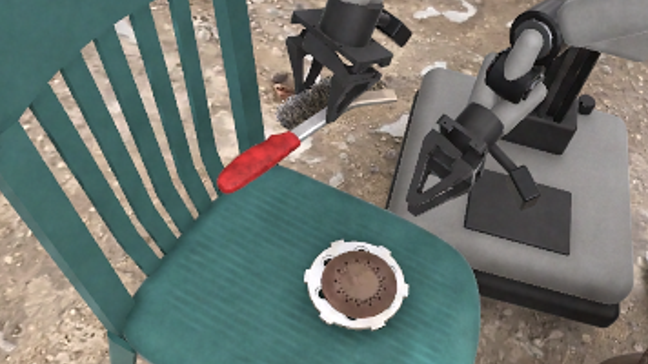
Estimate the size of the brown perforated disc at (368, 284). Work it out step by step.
Actual size ~ 9.4 cm
Edge pixels: (320, 284), (396, 284)
Apparent size = 396 - 320 = 76 px
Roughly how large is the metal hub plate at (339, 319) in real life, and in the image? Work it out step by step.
Actual size ~ 12.7 cm
Edge pixels: (304, 281), (407, 289)
Apparent size = sqrt((407 - 304)**2 + (289 - 281)**2) = 103 px
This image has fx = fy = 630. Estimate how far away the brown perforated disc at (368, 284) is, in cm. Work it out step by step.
Distance = focal length * actual size / apparent size = 630 * 9.4 / 76 = 77.9 cm
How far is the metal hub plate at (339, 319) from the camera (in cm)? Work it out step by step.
Distance = focal length * actual size / apparent size = 630 * 12.7 / 103 = 77.7 cm
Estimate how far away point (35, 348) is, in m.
1.08
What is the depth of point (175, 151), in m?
0.77
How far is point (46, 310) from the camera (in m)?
1.12
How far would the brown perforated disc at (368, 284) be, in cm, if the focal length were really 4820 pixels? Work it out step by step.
Distance = focal length * actual size / apparent size = 4820 * 9.4 / 76 = 596.2 cm
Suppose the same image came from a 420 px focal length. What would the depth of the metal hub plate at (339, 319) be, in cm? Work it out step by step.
Distance = focal length * actual size / apparent size = 420 * 12.7 / 103 = 51.8 cm
